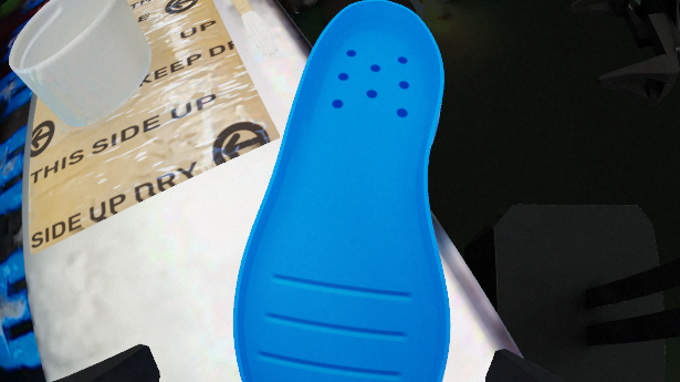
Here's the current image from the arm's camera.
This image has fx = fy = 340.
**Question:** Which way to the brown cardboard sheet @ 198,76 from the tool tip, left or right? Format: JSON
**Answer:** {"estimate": "left"}

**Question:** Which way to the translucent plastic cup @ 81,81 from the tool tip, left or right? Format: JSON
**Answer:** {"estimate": "left"}

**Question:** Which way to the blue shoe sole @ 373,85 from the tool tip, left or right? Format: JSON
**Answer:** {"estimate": "right"}

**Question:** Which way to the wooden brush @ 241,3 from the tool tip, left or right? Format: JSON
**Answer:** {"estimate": "left"}

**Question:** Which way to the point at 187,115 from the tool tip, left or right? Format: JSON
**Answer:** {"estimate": "left"}

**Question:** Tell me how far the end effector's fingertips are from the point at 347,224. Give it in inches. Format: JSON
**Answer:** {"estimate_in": 2.8}

